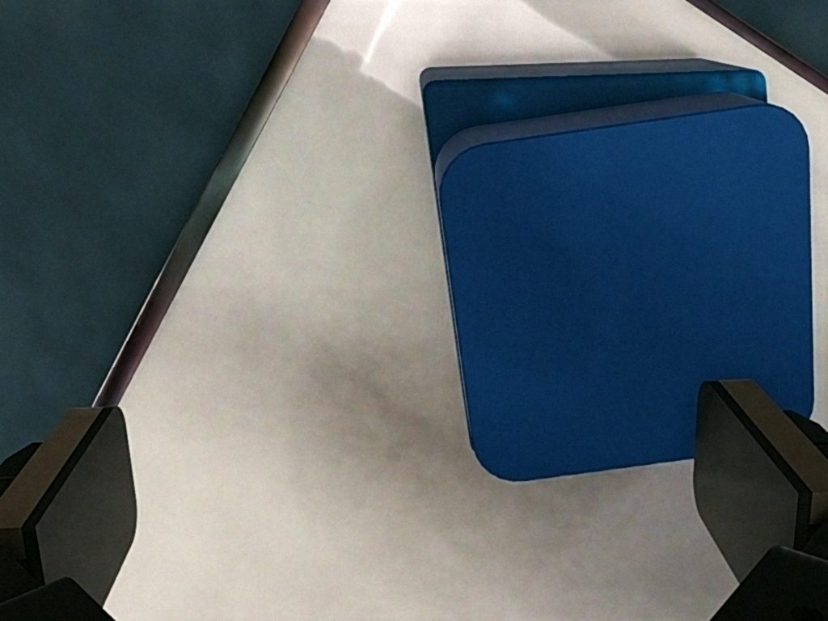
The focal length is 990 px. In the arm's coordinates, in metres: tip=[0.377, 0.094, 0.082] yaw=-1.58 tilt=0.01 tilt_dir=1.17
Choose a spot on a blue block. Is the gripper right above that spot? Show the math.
Blue block: at (599, 256)
Going straight down, the gripper lands at: (409, 288)
Error right in the image ≈ 0.033 m
Error up in the image ≈ 0.022 m
Image right, in the arm's axes = (cos(yaw), sin(yaw)) = (cos(-1.58), sin(-1.58)) = (-0.009, -1.000)
Image up, in the arm's axes = (-sin(yaw), cos(yaw)) = (1.000, -0.009)
Move = error right · image right + error up · image up = 0.033 · (-0.009, -1.000) + 0.022 · (1.000, -0.009) = (0.022, -0.033) m
Goal = tip + move = (0.377, 0.094) + (0.022, -0.033) = (0.399, 0.061) m
Distance to move = √(0.022² + (-0.033)²) = 0.040 m
Lined up (within 0.02 m)? 0.040 ≥ 0.02, so no
